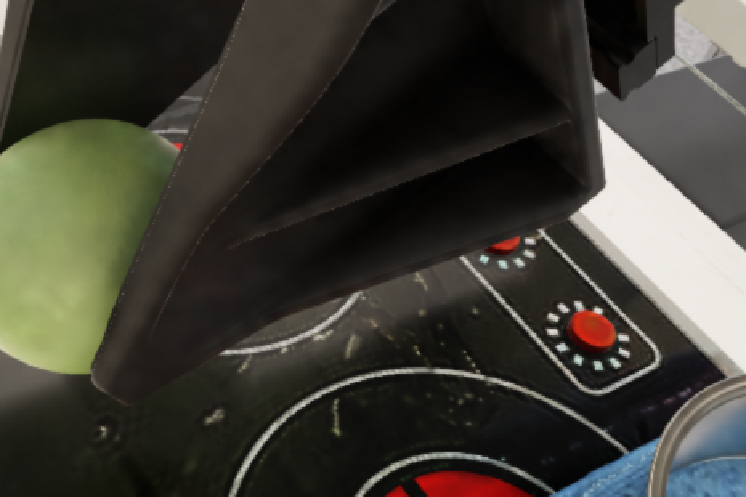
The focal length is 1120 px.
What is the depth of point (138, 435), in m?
0.231
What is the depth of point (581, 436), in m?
0.257
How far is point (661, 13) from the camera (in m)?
0.150
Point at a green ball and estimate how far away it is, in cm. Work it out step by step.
Location: (101, 189)
Edge pixels: (1, 349), (93, 118)
Size in pixels = sqrt((93 - 1)^2 + (349 - 118)^2) = 249 px
Actual size: about 3.7 cm
Distance = focal length * actual size / size in pixels = 1120 * 3.7 / 249 = 16.6 cm
